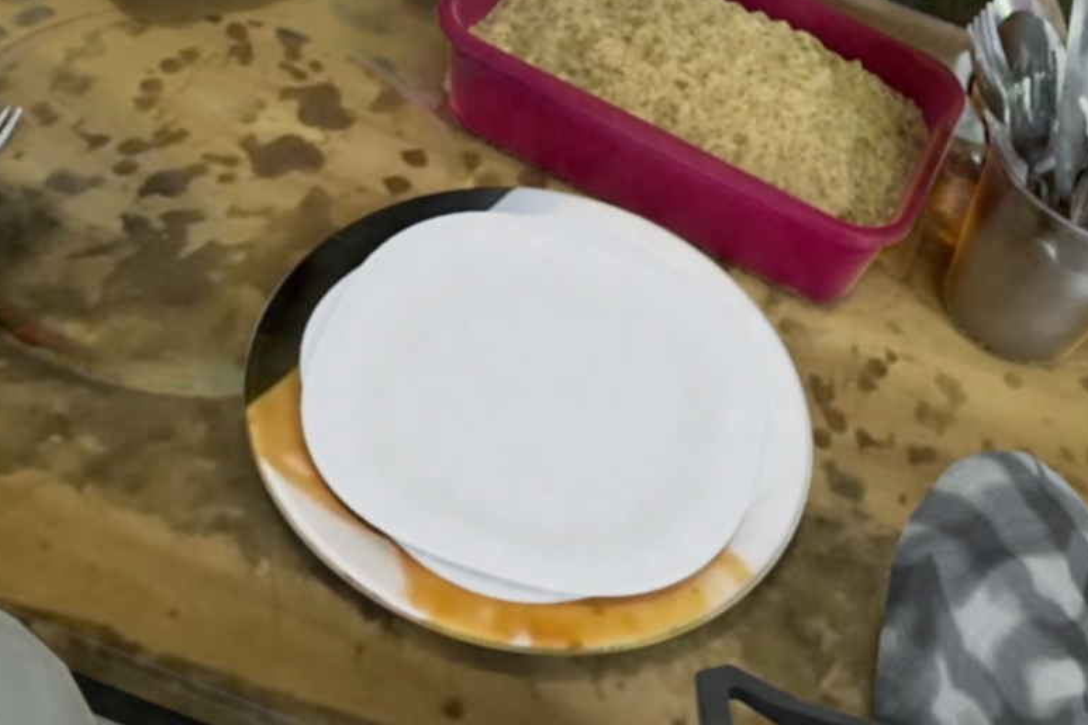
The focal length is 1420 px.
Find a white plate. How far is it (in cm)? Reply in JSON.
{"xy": [615, 370], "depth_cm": 68.7}
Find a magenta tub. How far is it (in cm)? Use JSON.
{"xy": [577, 124], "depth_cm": 76.1}
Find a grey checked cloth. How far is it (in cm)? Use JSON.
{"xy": [1036, 575], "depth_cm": 60.8}
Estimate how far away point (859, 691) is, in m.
0.63
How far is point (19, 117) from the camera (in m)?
0.72
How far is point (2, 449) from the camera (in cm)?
59.6
